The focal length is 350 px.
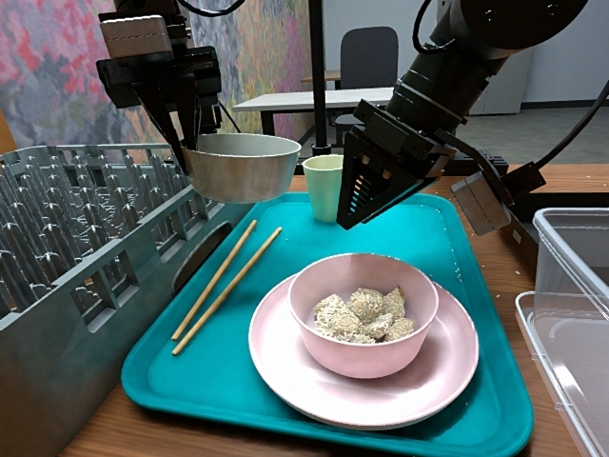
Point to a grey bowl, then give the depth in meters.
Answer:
(244, 169), 0.299 meters

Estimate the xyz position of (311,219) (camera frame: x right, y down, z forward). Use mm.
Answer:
(11, -14, 534)

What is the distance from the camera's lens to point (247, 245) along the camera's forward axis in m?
0.476

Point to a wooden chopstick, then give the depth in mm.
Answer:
[194,311], 348 mm

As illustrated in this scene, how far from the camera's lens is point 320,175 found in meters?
0.474

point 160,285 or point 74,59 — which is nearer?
point 160,285

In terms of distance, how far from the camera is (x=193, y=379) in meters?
0.281

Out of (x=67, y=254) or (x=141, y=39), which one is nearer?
(x=141, y=39)

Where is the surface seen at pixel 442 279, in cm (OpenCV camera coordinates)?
(15.0, 5.5, 37.6)

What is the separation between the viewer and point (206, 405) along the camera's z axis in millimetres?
259

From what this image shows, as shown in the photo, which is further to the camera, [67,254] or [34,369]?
[67,254]

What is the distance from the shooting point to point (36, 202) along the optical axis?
0.550m

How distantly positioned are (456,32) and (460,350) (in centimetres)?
23.0

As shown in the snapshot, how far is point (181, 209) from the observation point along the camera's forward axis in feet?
1.634

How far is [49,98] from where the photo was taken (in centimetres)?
102.7

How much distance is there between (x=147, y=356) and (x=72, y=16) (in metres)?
1.258

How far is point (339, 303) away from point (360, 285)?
0.135ft

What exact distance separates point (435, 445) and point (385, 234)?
289mm

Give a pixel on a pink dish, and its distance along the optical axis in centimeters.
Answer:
(359, 268), 33.6 centimeters

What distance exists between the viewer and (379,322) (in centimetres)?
29.4
